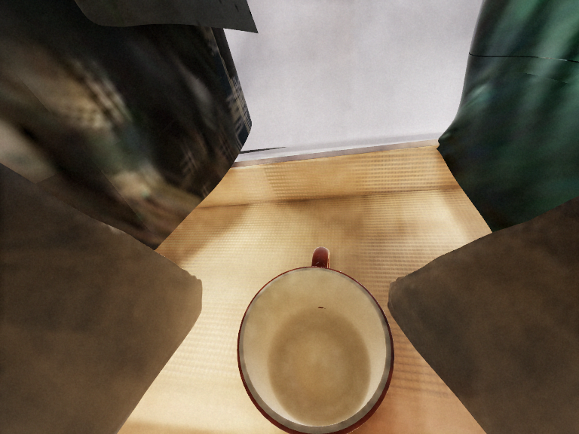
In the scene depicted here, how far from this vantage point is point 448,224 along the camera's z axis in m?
0.178

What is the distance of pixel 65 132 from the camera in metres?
0.114

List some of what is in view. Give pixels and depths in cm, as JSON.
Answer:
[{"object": "small cup", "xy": [304, 359], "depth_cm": 11.6}]

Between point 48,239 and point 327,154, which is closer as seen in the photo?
point 48,239

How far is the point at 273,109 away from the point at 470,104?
0.257m

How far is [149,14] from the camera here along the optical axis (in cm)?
11.8

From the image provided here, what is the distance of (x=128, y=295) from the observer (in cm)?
4.6

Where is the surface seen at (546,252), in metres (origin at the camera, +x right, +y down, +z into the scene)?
(0.042, 0.006, 0.034)

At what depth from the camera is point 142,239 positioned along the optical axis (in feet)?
0.513

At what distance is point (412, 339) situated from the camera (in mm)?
67

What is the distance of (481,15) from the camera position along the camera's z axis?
0.575 ft

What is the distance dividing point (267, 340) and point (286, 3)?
1.189 ft

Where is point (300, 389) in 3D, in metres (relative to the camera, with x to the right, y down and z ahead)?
(0.006, 0.088, 0.106)

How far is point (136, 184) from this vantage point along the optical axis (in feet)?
0.457

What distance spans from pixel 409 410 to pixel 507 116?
181 millimetres

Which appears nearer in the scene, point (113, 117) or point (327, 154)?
point (113, 117)

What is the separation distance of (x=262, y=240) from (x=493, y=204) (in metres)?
0.169
